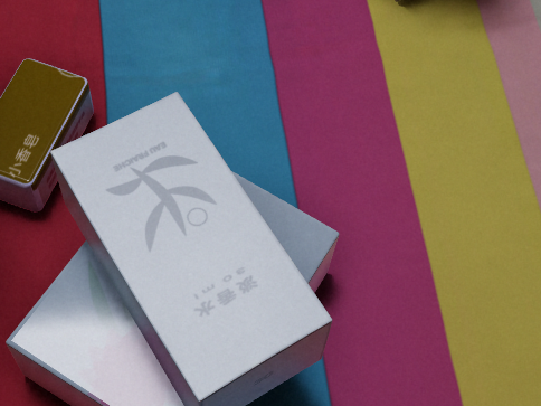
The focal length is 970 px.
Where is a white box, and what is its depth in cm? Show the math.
Pixel: (157, 228)
Opposite edges: (115, 120), (273, 388)
Size in pixels = √((273 - 115)² + (388 - 120)²) = 311 px
Actual size ≈ 8.7 cm
Distance from the camera = focal length × actual size / size in pixels = 970 × 8.7 / 311 = 27.1 cm
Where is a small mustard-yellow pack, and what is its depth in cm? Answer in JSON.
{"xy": [37, 92], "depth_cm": 33.4}
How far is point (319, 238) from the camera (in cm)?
30.5
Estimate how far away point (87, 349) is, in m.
0.282
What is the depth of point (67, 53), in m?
0.368
